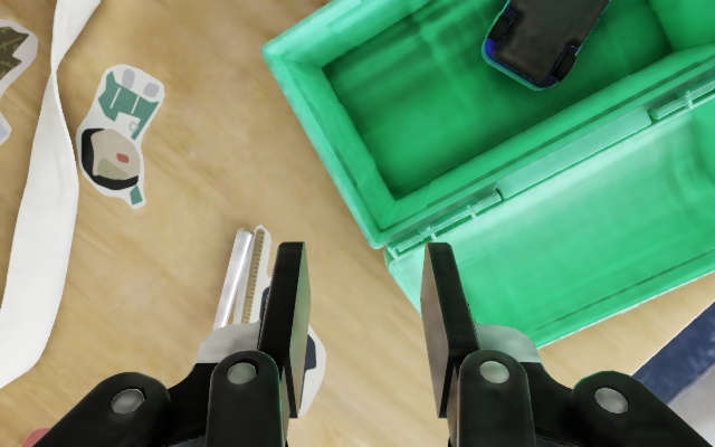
The approach-axis offset between the TCP and the tote bag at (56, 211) is 10.3 cm.
In the comparison of pixel (329, 47) and pixel (59, 300), the gripper's nearest is pixel (329, 47).
The off-center distance of the tote bag from the gripper centerline is 14.7 cm to the left.
The lateral offset of pixel (626, 302) from the gripper fingertips is 10.2 cm to the right.
The axial distance from the jaws to pixel (626, 302) is 4.2 cm.
